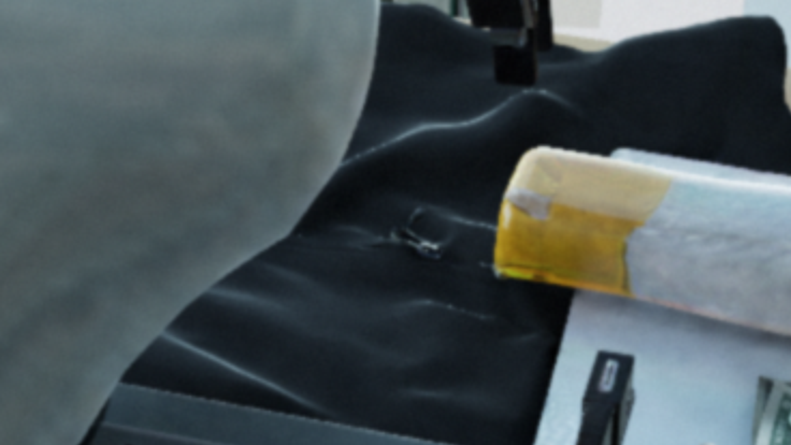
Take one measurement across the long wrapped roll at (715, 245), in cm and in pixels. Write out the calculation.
Actual span ~ 7.5 cm
Edges: (702, 315), (729, 180)
Span in the image = sqrt((729 - 702)**2 + (315 - 180)**2) = 138 px
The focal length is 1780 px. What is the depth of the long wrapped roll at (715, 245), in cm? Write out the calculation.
Depth = focal length * actual span / span in the image = 1780 * 7.5 / 138 = 96.7 cm
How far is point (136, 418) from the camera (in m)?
0.816
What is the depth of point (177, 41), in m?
0.282
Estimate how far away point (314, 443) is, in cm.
80.2
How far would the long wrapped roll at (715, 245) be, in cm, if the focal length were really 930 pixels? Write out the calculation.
Depth = focal length * actual span / span in the image = 930 * 7.5 / 138 = 50.5 cm
